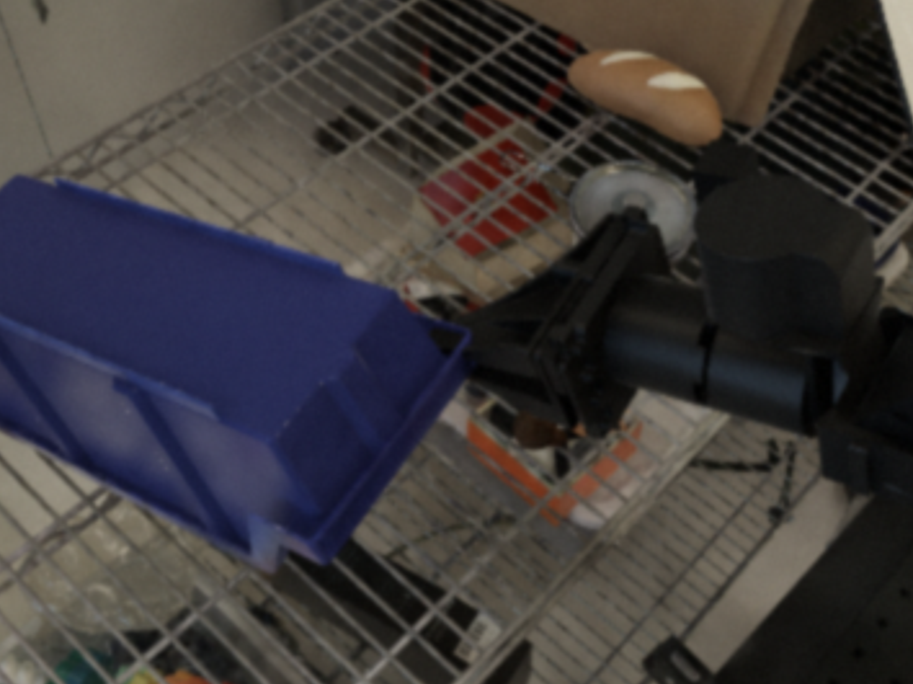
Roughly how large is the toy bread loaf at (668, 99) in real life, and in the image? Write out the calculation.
Actual size ≈ 13.8 cm
Opposite edges: (578, 58), (721, 124)
Size in pixels = √((721 − 578)² + (124 − 58)²) = 157 px
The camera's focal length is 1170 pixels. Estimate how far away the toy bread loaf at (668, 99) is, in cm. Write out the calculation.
Distance from the camera = focal length × actual size ÷ size in pixels = 1170 × 13.8 ÷ 157 = 102.8 cm
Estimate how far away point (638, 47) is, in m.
1.038
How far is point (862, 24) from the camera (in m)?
1.680
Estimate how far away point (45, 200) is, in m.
0.709
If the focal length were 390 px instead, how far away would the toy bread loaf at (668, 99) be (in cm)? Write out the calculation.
Distance from the camera = focal length × actual size ÷ size in pixels = 390 × 13.8 ÷ 157 = 34.3 cm
